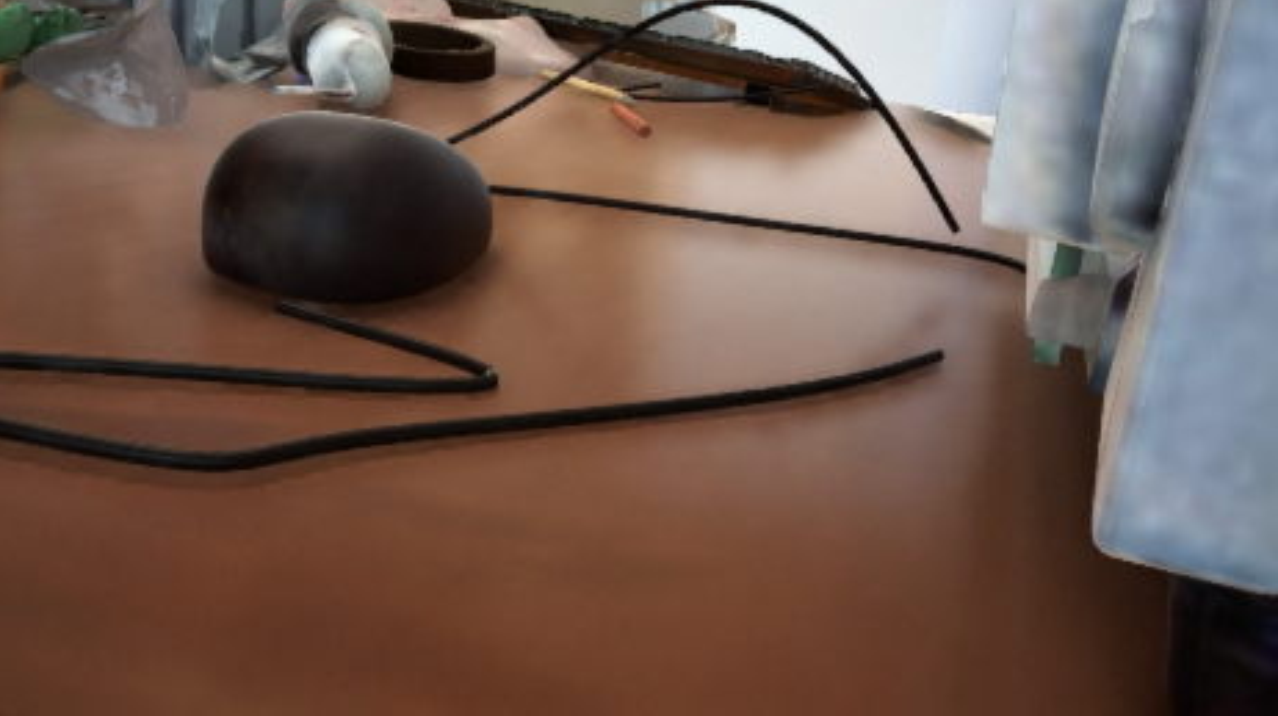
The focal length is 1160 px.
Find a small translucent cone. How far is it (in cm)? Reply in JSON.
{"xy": [100, 67], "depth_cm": 42.0}
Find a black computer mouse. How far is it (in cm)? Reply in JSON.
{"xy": [432, 211], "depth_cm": 24.9}
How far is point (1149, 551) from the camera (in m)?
0.109
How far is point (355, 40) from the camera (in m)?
0.540
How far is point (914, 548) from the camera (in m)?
0.160
